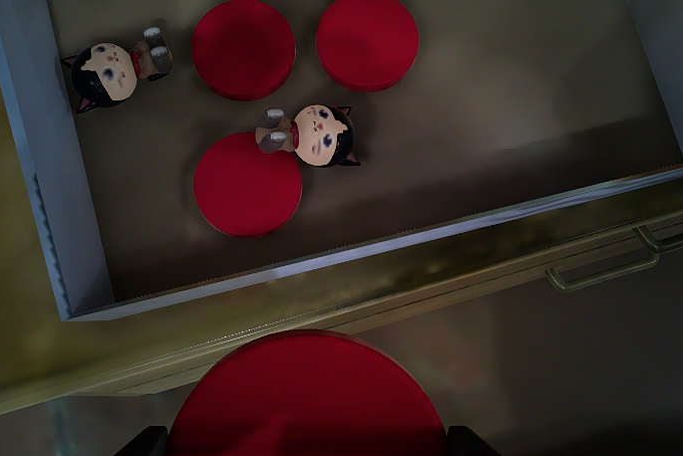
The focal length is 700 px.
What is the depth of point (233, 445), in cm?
10.7
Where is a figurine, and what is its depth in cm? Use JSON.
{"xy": [313, 143], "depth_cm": 28.1}
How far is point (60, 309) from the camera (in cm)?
24.3
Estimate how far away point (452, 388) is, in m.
0.652
